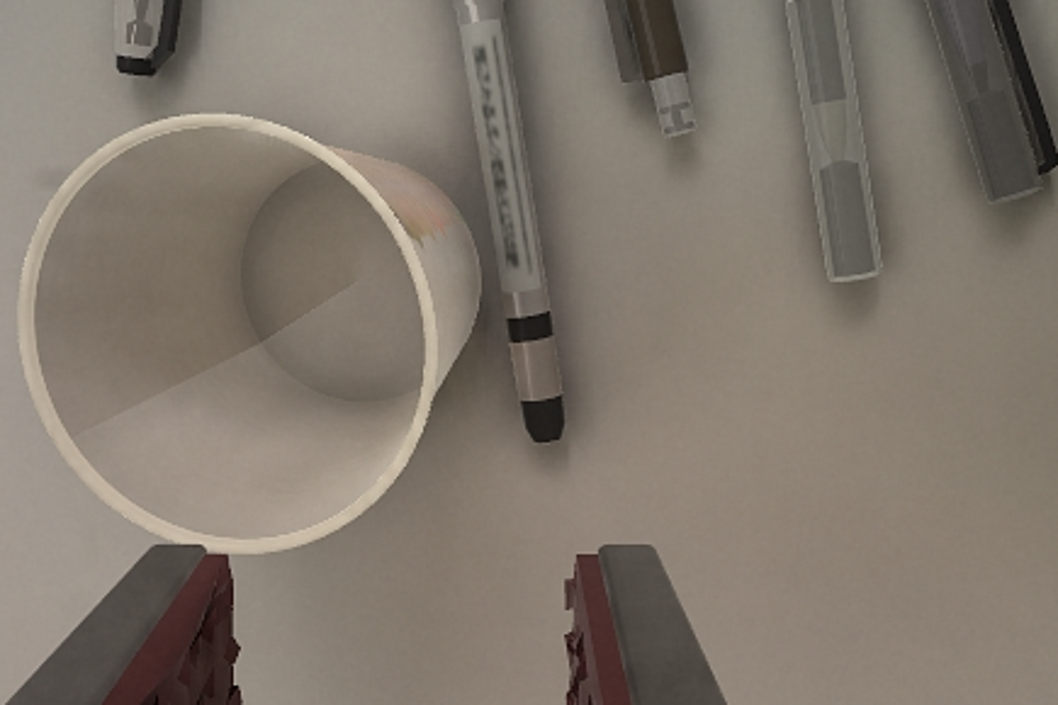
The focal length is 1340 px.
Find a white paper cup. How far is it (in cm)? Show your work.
Pixel: (186, 288)
Endpoints: (166, 539), (301, 133)
Span in the image = sqrt((301 - 166)**2 + (539 - 133)**2) = 428 px
Actual span ~ 7.6 cm
Depth = focal length * actual span / span in the image = 1340 * 7.6 / 428 = 23.8 cm
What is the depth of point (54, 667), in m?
0.096
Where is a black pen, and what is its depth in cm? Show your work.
Pixel: (969, 32)
Endpoints: (936, 36), (1011, 13)
Span in the image = sqrt((1011 - 936)**2 + (36 - 13)**2) = 78 px
Actual span ~ 1.3 cm
Depth = focal length * actual span / span in the image = 1340 * 1.3 / 78 = 22.3 cm
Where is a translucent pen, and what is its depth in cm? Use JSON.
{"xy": [833, 93], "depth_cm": 24.2}
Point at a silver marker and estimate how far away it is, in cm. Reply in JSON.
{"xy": [509, 207], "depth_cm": 25.9}
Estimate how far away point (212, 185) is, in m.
0.249
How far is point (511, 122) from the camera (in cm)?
25.7
